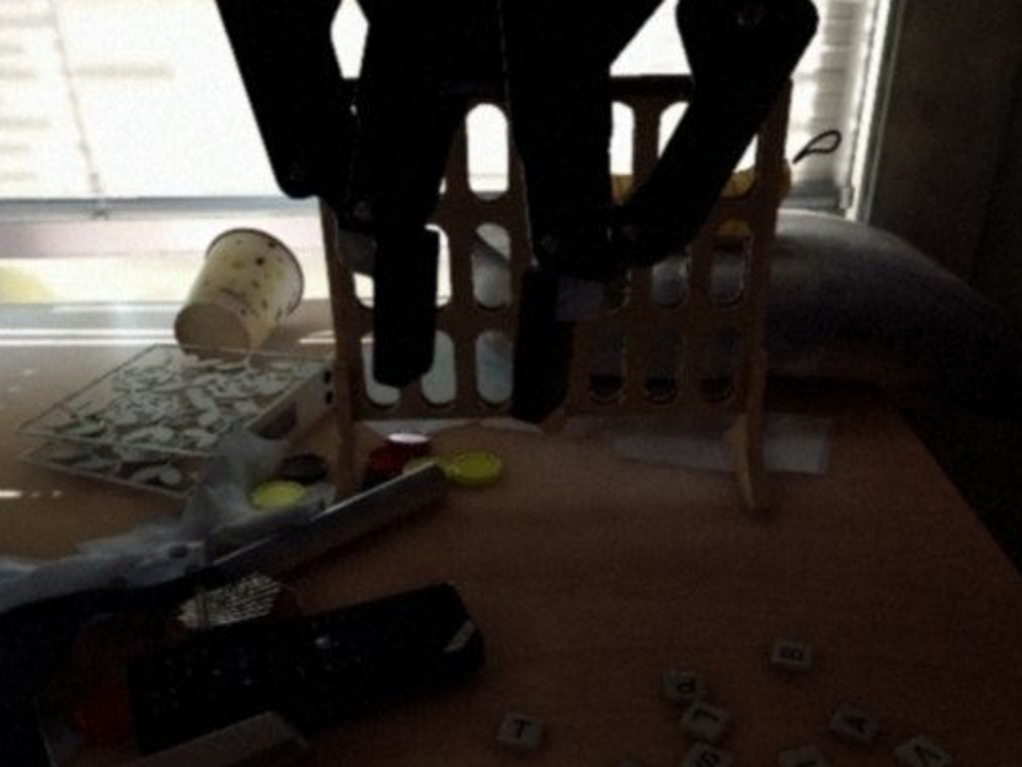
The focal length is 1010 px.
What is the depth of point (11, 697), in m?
0.453
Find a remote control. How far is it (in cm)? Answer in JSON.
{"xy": [185, 711], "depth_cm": 44.5}
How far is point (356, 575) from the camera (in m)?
0.574
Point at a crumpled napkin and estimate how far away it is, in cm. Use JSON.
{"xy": [1, 583], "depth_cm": 50.8}
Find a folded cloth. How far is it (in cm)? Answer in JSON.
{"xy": [932, 320], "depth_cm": 72.5}
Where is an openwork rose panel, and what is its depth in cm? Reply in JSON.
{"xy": [308, 408], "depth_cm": 71.6}
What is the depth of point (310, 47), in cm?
24.8
